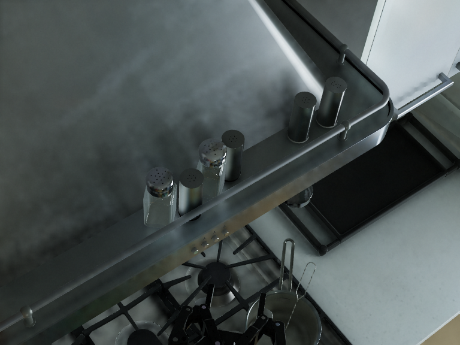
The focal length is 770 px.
width of the steel shaker at <298, 129>? Give it in cm. Leave out the unit.
Answer:
3
Is it the black griddle tray at <332, 205> or the steel shaker at <298, 129> that's closer to the camera?
Answer:
steel shaker
